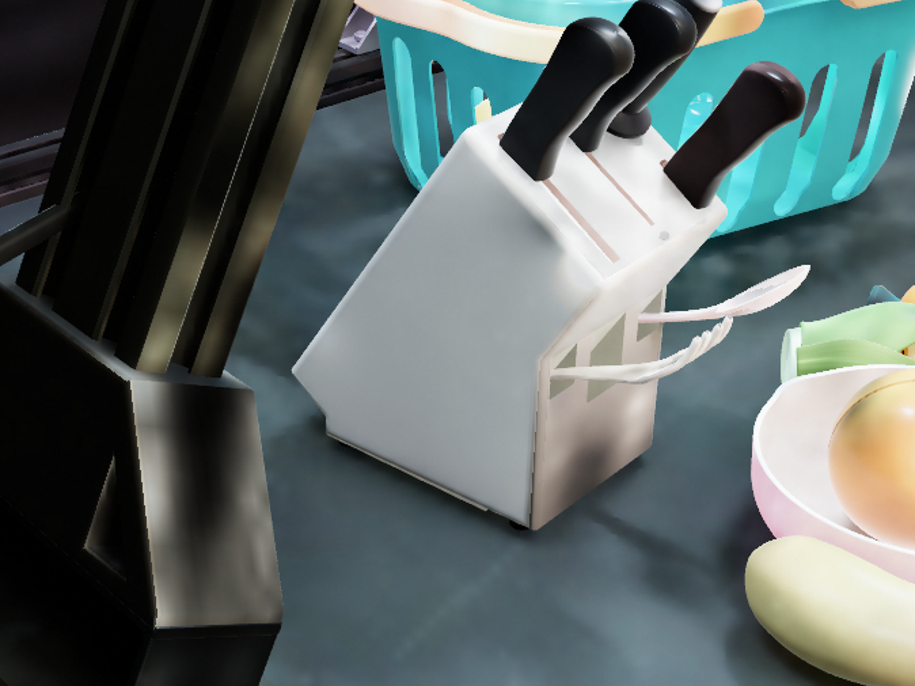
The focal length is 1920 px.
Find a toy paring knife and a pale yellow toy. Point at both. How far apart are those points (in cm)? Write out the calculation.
Toy paring knife: pixel (733, 129), depth ≈ 57.6 cm
Pale yellow toy: pixel (851, 605), depth ≈ 54.5 cm
Gap across the image ≈ 14.0 cm
Depth gap = 57.6 - 54.5 = 3.1 cm
Total distance = √(gap across the image² + depth gap²) = √(14.0² + 3.1²) = 14.3 cm
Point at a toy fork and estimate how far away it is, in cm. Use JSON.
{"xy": [585, 372], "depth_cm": 58.8}
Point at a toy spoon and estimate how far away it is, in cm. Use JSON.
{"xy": [767, 288], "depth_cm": 62.0}
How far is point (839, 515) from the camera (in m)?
0.631
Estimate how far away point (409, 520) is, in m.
0.631
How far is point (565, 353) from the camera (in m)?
0.601
